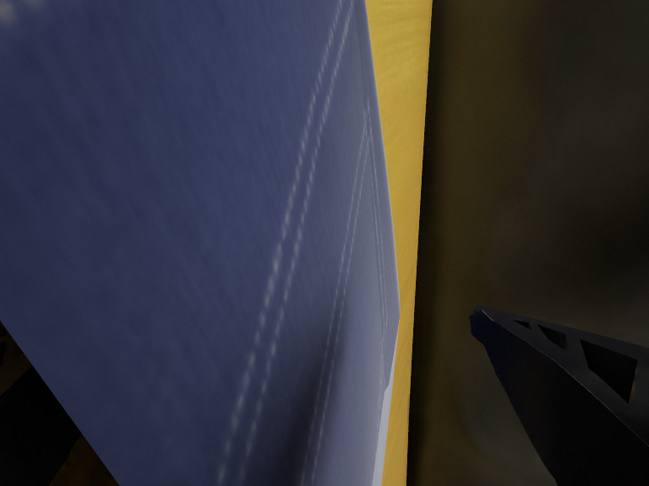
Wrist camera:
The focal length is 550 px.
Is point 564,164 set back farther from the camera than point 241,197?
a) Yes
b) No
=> a
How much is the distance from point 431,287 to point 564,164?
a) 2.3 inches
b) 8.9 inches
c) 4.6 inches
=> b
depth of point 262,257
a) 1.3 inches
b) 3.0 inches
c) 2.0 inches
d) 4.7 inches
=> b
